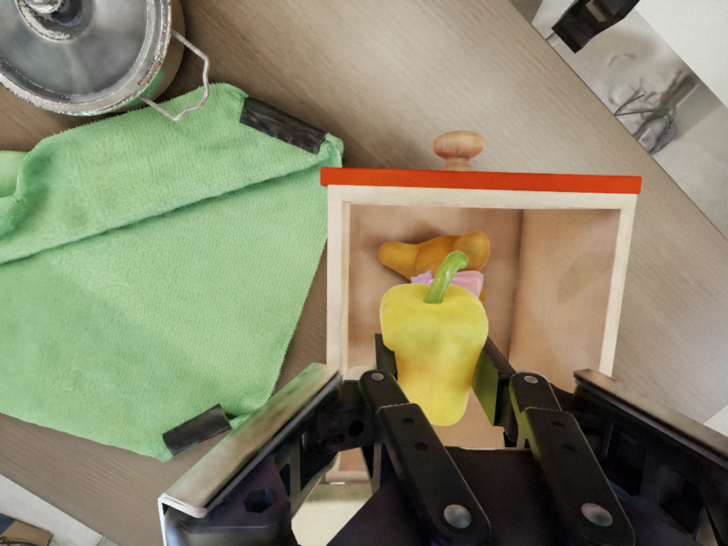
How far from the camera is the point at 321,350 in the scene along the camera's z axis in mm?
248

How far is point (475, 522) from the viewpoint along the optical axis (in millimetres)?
66

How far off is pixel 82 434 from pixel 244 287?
0.160m

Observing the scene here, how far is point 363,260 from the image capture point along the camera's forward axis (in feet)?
0.732

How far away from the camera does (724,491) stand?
0.079 meters

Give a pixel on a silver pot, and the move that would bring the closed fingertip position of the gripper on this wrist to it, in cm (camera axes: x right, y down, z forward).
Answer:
[158,75], offset (-13.4, -13.7, 2.1)

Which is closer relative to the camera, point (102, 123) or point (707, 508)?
point (707, 508)

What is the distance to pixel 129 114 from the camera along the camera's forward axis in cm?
20.3

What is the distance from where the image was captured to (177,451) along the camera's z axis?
0.840ft

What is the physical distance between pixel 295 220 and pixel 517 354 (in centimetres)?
15.5

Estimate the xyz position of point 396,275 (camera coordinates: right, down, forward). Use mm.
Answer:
(19, 2, 225)

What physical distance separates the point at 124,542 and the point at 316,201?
0.302 meters

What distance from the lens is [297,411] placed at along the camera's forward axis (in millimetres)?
98

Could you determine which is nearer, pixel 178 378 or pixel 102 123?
pixel 102 123

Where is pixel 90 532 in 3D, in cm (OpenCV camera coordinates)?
(-84.9, 80.7, 116.0)

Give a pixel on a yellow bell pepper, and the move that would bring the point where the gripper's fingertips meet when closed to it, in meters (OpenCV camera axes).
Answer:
(440, 315), offset (0.000, -0.020, -0.026)

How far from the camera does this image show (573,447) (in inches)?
3.35

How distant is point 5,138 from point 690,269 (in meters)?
0.419

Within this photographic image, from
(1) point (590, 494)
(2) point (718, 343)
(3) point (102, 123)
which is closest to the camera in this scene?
(1) point (590, 494)
